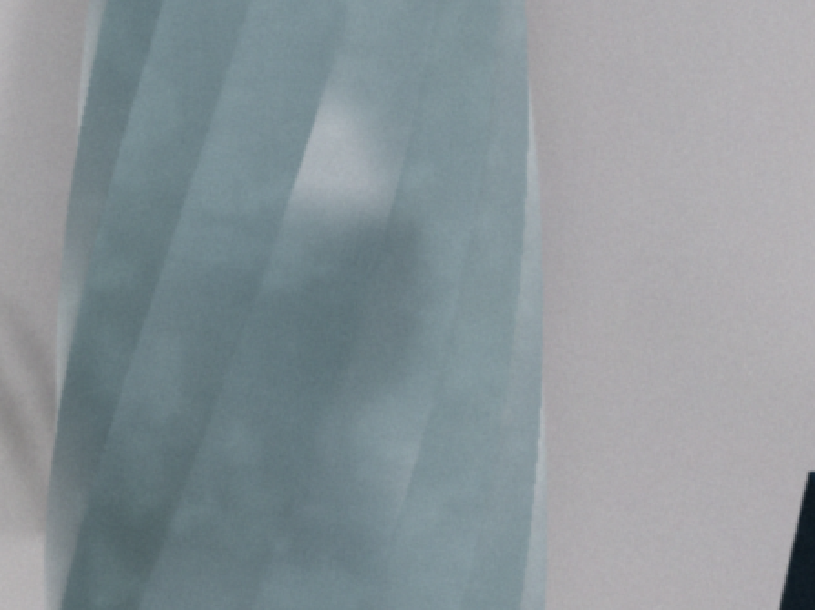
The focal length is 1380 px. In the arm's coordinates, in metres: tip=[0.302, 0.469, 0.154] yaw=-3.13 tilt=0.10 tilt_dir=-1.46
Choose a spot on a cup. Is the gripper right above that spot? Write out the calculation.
Cup: pixel (250, 166)
Where the gripper would land: (242, 244)
Gap right in the picture ≈ 0.001 m
Gap up in the picture ≈ 0.010 m
Picture right, in the arm's axes = (cos(yaw), sin(yaw)) = (cos(-3.13), sin(-3.13)) = (-1.000, -0.012)
Picture up, in the arm's axes = (-sin(yaw), cos(yaw)) = (0.012, -1.000)
Move = gap right × picture right + gap up × picture up = 0.001 × (-1.000, -0.012) + 0.010 × (0.012, -1.000) = (-0.001, -0.010) m
Target = tip + move = (0.302, 0.469) + (-0.001, -0.010) = (0.301, 0.459) m
Length of the move = √((-0.001)² + (-0.010)²) = 0.010 m
Lined up (within 0.02 m)? 0.010 < 0.02, so yes
